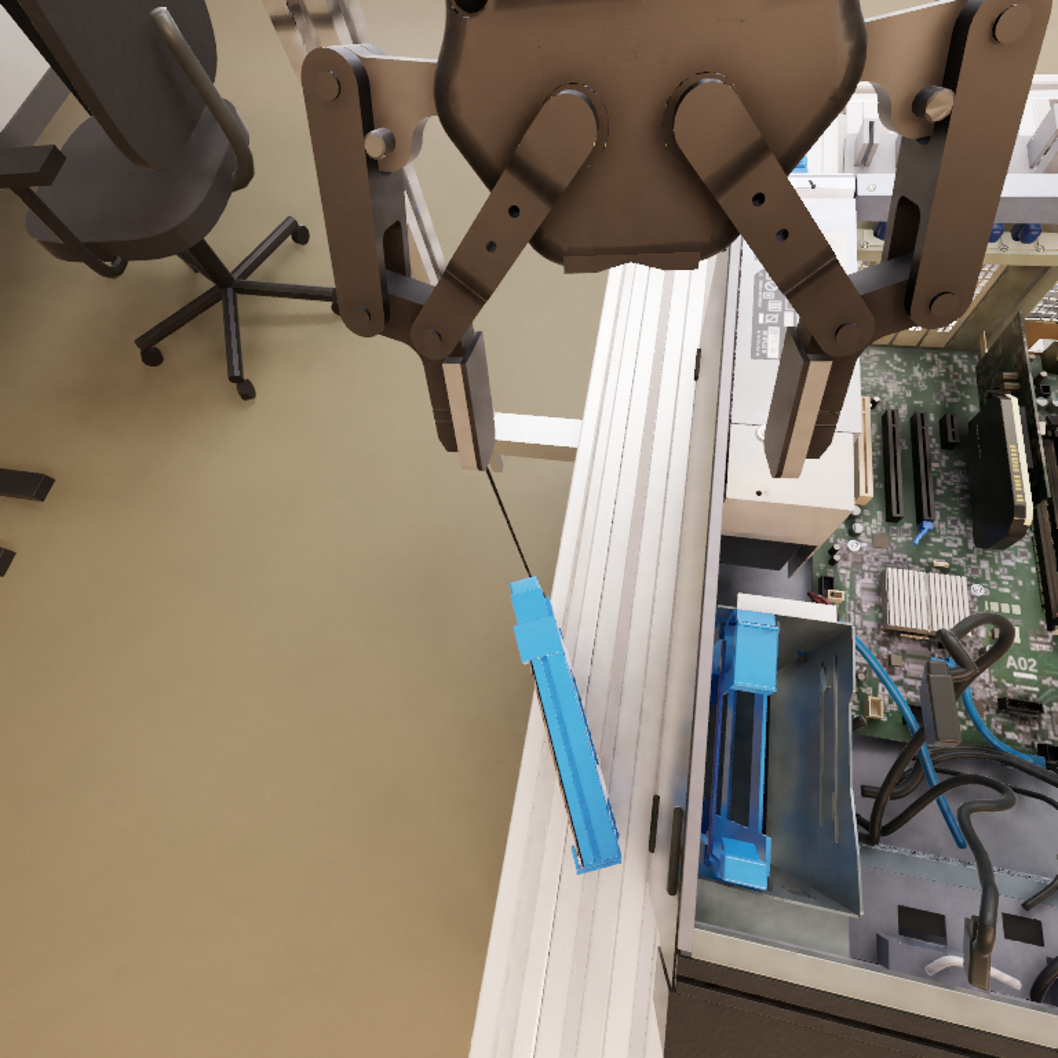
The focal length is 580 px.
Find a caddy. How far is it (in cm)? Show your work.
Position in the image: (745, 639)
Edges: (733, 882), (745, 610)
Apparent span = sqrt((745 - 733)^2 + (882 - 610)^2) = 272 px
Actual span: about 11.2 cm
Depth = focal length * actual span / apparent span = 580 * 11.2 / 272 = 23.9 cm
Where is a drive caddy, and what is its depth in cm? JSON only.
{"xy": [531, 637], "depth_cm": 33.8}
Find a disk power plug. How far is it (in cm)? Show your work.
Position in the image: (934, 697)
Edges: (933, 660), (944, 746)
Apparent span = sqrt((944 - 933)^2 + (746 - 660)^2) = 87 px
Actual span: about 2.8 cm
Depth = focal length * actual span / apparent span = 580 * 2.8 / 87 = 18.7 cm
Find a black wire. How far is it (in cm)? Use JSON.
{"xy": [949, 641], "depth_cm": 20.3}
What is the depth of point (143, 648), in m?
1.398
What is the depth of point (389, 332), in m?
0.158
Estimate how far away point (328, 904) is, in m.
1.135
